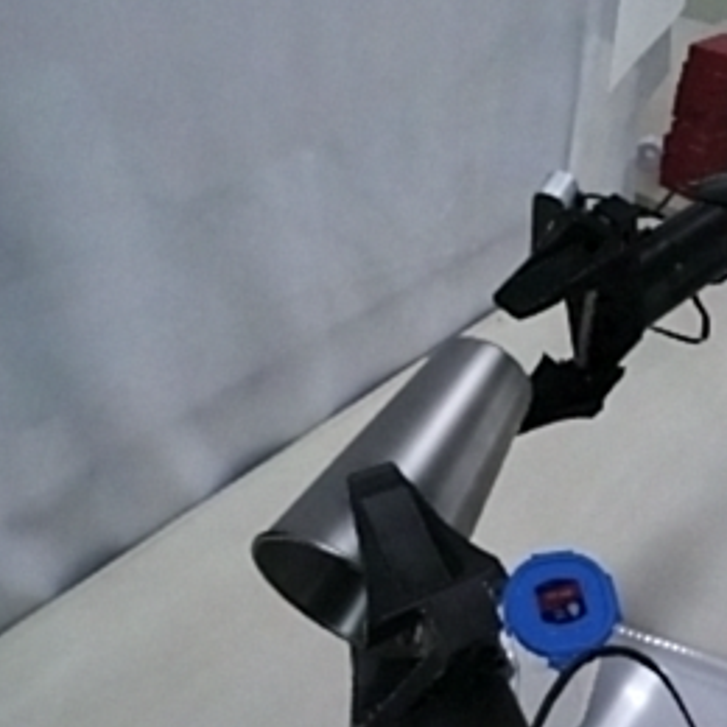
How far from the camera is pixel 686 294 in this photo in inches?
16.87

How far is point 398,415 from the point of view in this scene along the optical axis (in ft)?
1.152

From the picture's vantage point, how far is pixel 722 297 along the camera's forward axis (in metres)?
1.036

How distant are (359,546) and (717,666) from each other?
0.512 metres

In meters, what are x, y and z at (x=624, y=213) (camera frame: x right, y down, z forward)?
(0.146, -0.082, 0.363)

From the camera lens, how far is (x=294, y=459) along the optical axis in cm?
90.6

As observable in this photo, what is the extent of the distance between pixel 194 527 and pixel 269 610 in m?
0.143

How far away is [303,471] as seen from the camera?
2.925 ft

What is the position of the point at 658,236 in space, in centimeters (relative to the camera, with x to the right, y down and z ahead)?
(19.6, -8.3, 42.9)

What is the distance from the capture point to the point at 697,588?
0.693 meters

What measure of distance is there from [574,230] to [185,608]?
578mm

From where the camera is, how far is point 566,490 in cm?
81.0

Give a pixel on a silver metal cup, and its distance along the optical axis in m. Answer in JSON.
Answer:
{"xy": [459, 457], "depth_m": 0.336}

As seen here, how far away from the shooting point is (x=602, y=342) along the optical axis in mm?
442
